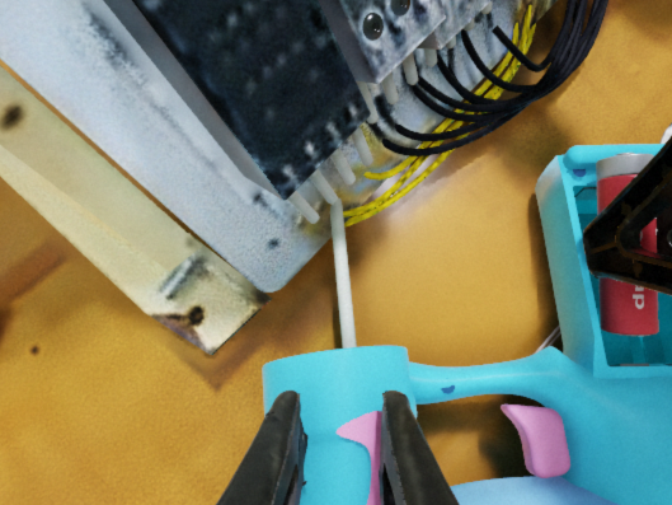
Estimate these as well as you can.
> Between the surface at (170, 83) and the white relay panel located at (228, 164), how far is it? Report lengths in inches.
0.9
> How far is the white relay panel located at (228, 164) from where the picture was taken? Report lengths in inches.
4.5
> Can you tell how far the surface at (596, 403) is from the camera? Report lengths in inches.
4.2
